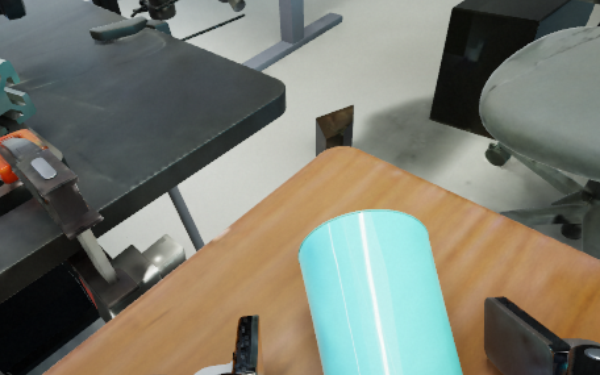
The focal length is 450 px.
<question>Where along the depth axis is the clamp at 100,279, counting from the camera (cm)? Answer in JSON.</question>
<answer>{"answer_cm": 24.6}</answer>
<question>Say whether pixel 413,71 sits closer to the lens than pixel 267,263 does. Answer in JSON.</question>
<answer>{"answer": false}</answer>
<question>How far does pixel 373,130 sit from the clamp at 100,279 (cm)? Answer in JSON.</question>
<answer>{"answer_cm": 136.9}</answer>
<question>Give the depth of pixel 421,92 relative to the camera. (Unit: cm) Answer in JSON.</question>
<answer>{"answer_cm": 170.8}</answer>
